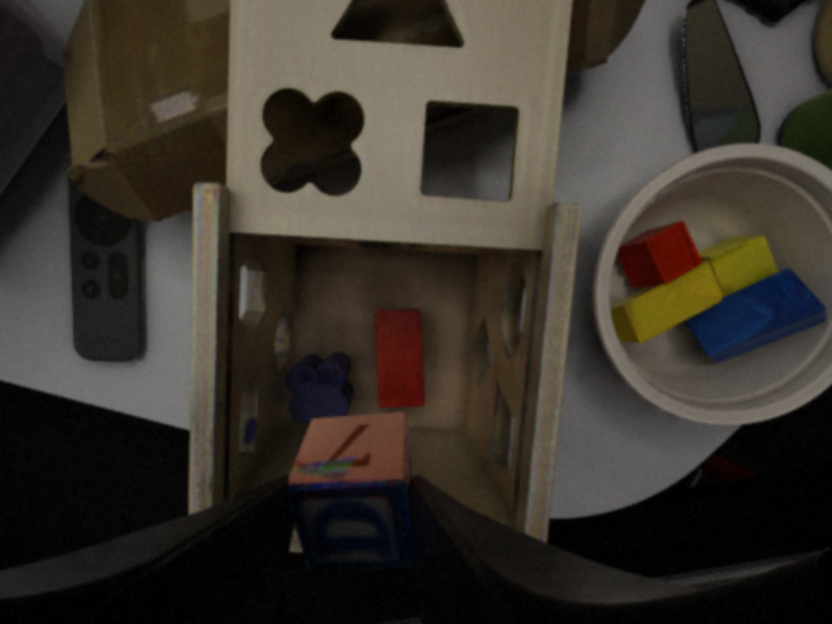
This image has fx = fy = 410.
Is the red block at (405, 347) within 22 mm of the gripper's line of approach? Return a boolean.
False
Alignment to the small red block at (650, 248), two components please: lateral and vertical. [millimeters]
Right: 171 mm; up: 5 mm
Estimate the straight-line distance from the gripper tips to the long yellow block at (655, 309). [millimeters]
235 mm
How far in the gripper's pointing direction does the blue block at (793, 307) lie beyond the fingertips (millimeters)?
133 mm
What is the full left/right, up/down, forward/back move of the jaws toward the metal cake server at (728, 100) (millimeters)?
Right: 235 mm; up: 81 mm; forward: 234 mm
State whether the blue block at (793, 307) appears left or right of the gripper.
Right
